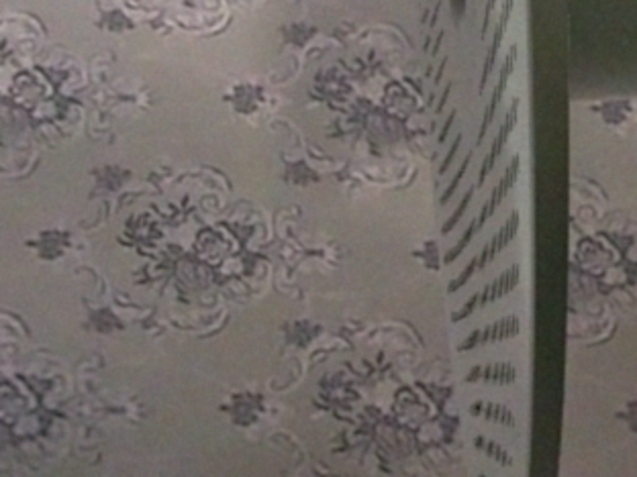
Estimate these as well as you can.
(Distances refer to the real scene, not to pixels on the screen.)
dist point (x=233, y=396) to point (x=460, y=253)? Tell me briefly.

Best guess: 33.8 centimetres.

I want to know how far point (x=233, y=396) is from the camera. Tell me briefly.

I'd say 59.5 centimetres.

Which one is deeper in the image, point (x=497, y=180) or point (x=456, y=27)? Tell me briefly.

That's point (x=456, y=27).

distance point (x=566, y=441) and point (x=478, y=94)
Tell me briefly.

Best guess: 39.8 centimetres.

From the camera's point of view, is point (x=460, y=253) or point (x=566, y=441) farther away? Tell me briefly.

It's point (x=566, y=441).

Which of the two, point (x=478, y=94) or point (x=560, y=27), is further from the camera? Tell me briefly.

That would be point (x=478, y=94).

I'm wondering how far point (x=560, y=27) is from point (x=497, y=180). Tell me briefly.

~4.8 centimetres

